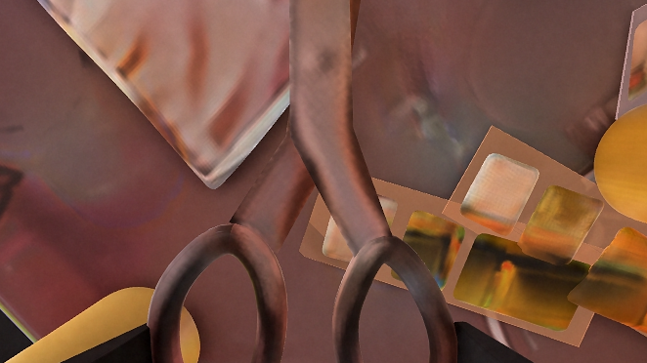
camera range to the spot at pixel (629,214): 19 centimeters
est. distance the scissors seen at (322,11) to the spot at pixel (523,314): 20 centimeters
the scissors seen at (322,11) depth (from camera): 8 centimeters
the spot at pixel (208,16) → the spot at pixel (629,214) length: 23 centimeters
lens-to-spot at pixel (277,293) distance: 8 centimeters
